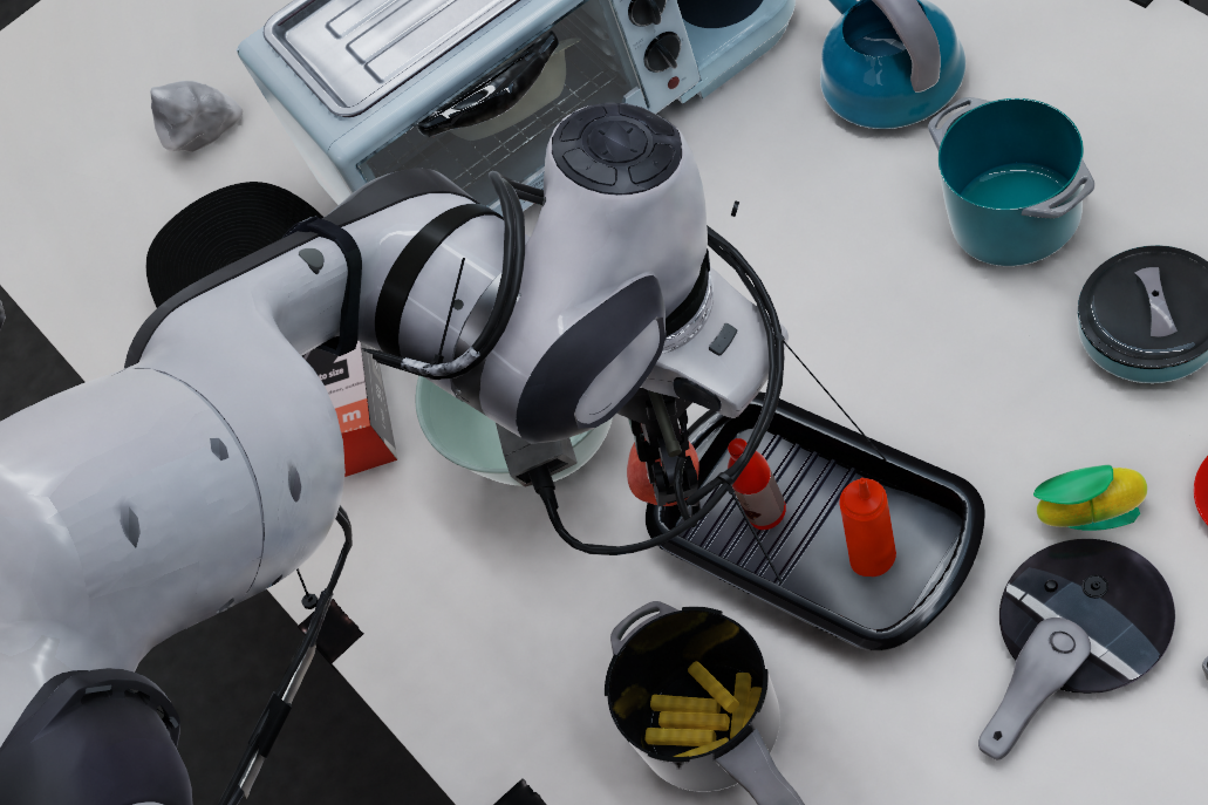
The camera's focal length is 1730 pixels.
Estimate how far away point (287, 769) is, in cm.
222.2
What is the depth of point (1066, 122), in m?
1.366
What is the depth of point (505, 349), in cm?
88.7
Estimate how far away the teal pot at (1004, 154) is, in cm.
138.8
